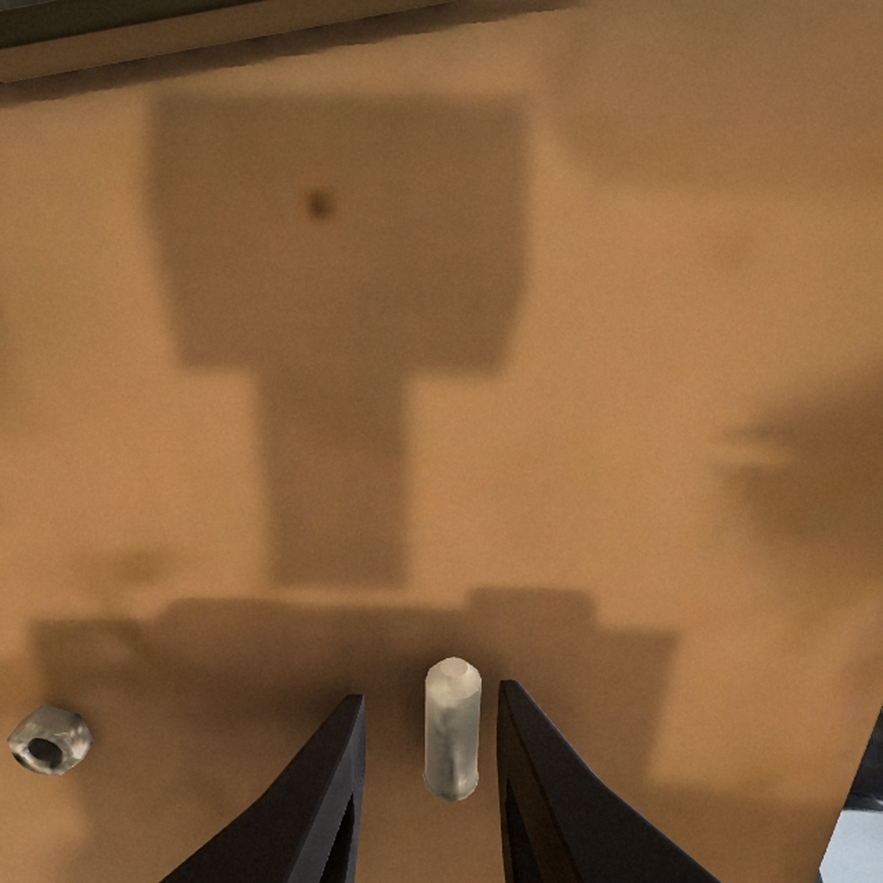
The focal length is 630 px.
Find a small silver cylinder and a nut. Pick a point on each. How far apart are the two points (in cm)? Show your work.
Small silver cylinder: at (455, 720), depth ≈ 10.2 cm
Nut: at (47, 745), depth ≈ 11.6 cm
Difference in the image plane ≈ 7.6 cm
Depth difference = 11.6 − 10.2 = 1.4 cm
Total distance = √(difference in the image plane² + depth difference²) = √(7.6² + 1.4²) = 7.7 cm
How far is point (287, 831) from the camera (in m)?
0.066
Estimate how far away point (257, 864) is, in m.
0.060
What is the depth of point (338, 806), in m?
0.082
